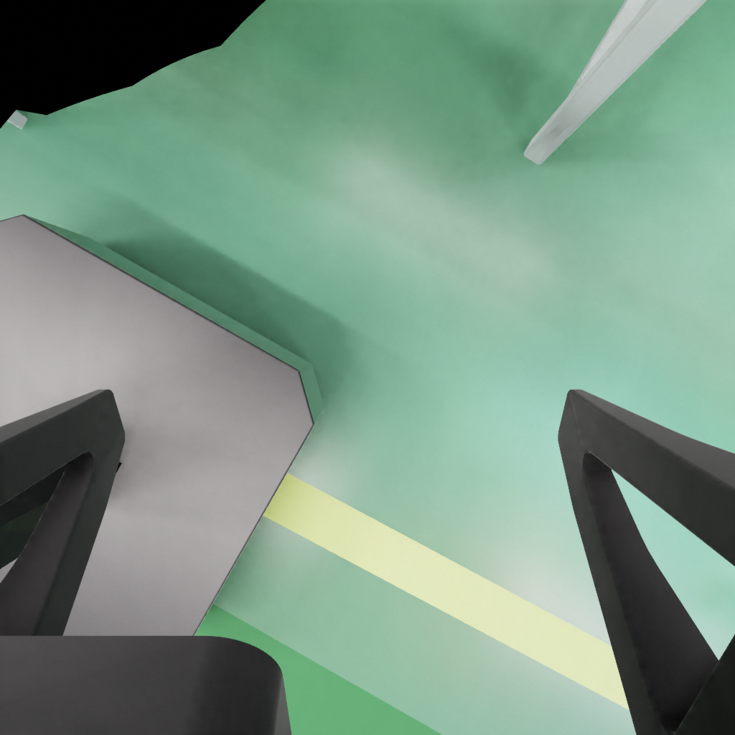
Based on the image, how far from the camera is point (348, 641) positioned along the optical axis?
1.152m

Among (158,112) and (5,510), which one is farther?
(158,112)

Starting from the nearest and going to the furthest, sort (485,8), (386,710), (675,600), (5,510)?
(675,600)
(5,510)
(485,8)
(386,710)

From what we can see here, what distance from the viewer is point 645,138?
3.599ft

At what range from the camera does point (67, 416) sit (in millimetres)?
106

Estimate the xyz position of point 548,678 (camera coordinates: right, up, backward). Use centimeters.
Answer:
(36.9, -63.6, -115.7)

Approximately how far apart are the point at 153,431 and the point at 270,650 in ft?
1.855

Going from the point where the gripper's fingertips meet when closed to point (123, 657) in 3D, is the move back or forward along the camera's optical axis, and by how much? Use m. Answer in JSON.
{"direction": "back", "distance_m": 0.082}

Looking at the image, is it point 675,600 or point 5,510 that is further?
point 5,510

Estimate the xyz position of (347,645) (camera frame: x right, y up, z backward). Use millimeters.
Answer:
(-42, -566, -1152)

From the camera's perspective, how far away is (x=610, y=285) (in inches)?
43.80

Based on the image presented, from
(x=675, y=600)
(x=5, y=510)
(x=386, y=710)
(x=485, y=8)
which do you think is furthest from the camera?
(x=386, y=710)

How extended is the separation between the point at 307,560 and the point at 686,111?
115.2 centimetres

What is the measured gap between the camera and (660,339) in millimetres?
1119

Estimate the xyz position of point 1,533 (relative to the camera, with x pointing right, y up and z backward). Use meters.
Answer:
(-0.389, -0.176, -0.601)

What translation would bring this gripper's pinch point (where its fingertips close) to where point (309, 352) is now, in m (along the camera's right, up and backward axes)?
(-0.110, 0.041, -0.991)

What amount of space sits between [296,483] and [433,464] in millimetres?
275

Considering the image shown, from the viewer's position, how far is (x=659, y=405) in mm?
1126

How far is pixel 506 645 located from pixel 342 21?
4.179 feet

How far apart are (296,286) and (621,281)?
0.639 metres

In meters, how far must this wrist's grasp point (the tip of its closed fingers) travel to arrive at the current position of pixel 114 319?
0.840

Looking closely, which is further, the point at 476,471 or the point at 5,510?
the point at 476,471

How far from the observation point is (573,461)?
4.75 inches

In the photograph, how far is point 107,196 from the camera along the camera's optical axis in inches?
43.35

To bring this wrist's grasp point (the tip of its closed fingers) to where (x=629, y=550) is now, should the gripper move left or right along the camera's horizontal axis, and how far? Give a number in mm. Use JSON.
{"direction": "right", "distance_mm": 55}

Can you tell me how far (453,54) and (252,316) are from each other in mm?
636

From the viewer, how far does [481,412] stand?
1.126m
